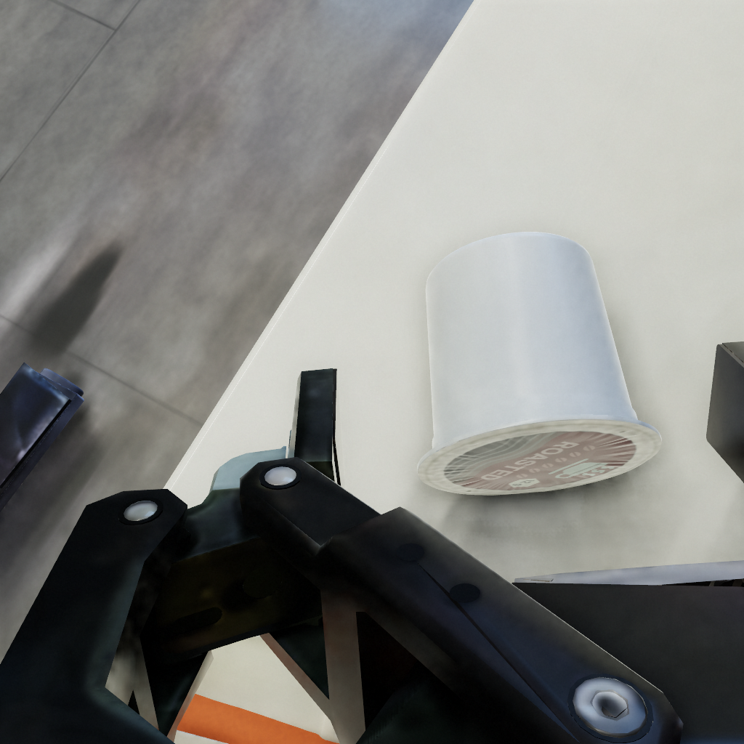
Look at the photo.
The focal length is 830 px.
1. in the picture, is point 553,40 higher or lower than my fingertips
higher
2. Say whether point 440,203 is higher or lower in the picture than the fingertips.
higher
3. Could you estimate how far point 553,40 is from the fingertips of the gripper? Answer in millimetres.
119
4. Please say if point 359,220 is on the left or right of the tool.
left
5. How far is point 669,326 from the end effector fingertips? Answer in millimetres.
64
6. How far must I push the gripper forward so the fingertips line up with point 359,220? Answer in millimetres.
64
